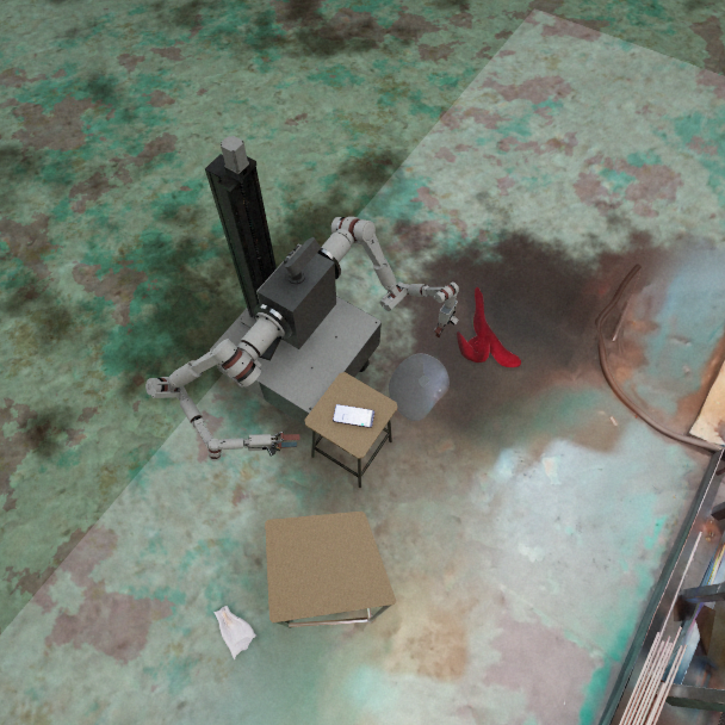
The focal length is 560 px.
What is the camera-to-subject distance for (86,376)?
2.854 m

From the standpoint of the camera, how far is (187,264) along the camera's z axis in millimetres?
3200

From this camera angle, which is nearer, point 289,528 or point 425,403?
point 289,528

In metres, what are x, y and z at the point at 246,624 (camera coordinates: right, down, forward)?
(-0.489, 1.096, 2.286)

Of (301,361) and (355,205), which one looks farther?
(355,205)

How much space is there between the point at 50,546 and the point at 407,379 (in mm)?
1807

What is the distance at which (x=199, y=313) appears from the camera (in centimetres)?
304.4

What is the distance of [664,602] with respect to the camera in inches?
92.47

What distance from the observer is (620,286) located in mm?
3057

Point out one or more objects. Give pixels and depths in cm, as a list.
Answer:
- pale grey rounded blob [421,382]: 272.5 cm
- white rag [234,639]: 226.2 cm
- low stool [352,388]: 235.9 cm
- hose [613,301]: 300.7 cm

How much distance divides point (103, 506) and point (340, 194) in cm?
219.6

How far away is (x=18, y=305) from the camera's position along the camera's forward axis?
305.5 centimetres

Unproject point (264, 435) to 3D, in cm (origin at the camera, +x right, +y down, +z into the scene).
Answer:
(-37.2, 27.5, 208.7)

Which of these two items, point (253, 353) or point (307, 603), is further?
point (253, 353)

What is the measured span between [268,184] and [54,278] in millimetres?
1367

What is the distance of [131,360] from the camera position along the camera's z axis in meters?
2.900

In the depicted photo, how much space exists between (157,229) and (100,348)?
829 millimetres

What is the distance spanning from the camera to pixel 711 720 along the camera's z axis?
7.042 ft
